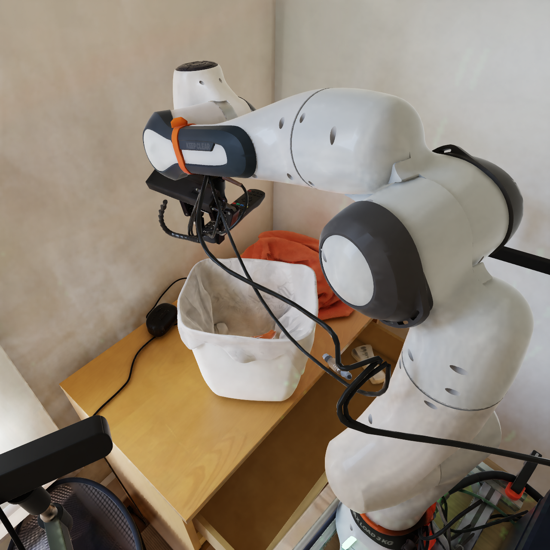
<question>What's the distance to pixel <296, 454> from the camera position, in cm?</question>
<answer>about 114.9cm</answer>
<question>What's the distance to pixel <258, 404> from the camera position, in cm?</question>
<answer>about 101.0cm</answer>
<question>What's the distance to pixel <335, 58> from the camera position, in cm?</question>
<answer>about 107.9cm</answer>
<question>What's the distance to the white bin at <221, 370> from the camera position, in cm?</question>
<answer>about 89.3cm</answer>
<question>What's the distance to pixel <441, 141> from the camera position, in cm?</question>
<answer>about 100.6cm</answer>
